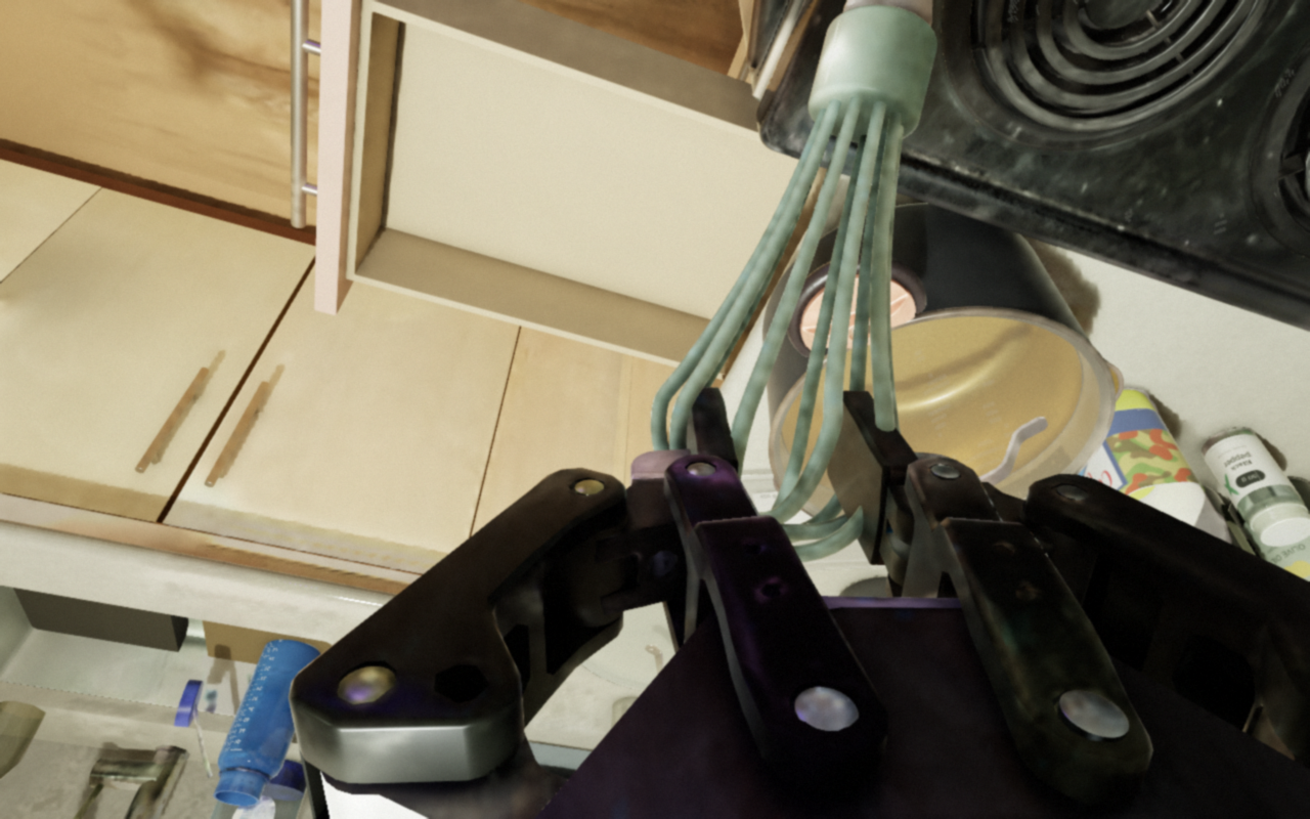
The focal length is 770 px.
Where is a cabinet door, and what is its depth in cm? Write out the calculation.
Location: (159, 374)
Edges: (5, 278), (223, 408)
Size in the image = sqrt((223 - 5)^2 + (408 - 278)^2) = 254 px
Real size: about 40.9 cm
Depth = focal length * real size / size in the image = 770 * 40.9 / 254 = 124.0 cm
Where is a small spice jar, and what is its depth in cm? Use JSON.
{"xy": [1230, 455], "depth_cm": 69.2}
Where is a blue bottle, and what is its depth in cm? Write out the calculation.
Location: (280, 660)
Edges: (236, 711), (293, 734)
Size in the image = sqrt((293 - 236)^2 + (734 - 711)^2) = 61 px
Real size: about 9.4 cm
Depth = focal length * real size / size in the image = 770 * 9.4 / 61 = 118.7 cm
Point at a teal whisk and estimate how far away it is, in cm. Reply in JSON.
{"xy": [856, 72], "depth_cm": 16.2}
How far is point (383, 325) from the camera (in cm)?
139.4
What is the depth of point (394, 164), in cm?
69.3
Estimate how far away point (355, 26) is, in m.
0.523
